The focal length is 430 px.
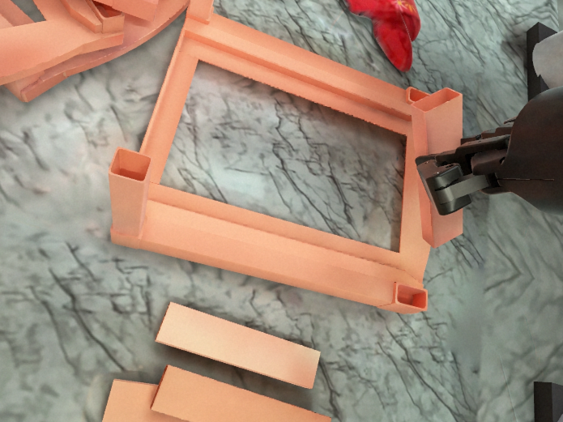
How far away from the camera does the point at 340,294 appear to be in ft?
1.518

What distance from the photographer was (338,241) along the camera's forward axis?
474mm

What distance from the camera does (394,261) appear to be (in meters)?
0.491

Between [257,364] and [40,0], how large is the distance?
40.7 centimetres

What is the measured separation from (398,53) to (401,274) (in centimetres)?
32.8

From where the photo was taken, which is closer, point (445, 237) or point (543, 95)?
point (543, 95)

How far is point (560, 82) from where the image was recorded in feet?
2.205

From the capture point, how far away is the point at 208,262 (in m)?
0.427

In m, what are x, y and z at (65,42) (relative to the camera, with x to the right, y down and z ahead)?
(-0.206, -0.160, 0.406)

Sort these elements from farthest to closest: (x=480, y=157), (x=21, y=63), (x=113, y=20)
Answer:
(x=113, y=20) > (x=21, y=63) > (x=480, y=157)

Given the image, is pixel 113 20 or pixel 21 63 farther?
pixel 113 20

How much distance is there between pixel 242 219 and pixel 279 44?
0.744 feet

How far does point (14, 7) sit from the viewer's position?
0.435m

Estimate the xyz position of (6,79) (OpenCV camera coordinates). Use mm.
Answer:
(-240, -115, 375)

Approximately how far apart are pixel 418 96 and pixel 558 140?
393 millimetres

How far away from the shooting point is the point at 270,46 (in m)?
0.513

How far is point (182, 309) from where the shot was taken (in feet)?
1.313
